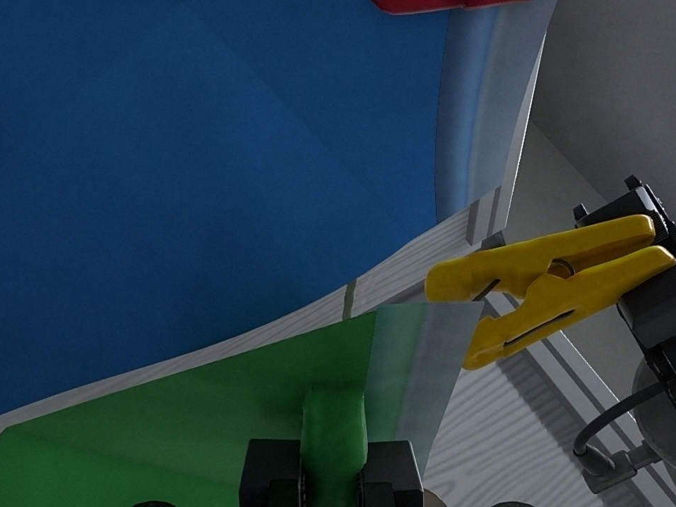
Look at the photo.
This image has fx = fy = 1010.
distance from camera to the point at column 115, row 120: 107 mm
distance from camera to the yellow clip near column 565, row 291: 227 mm
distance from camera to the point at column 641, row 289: 233 mm
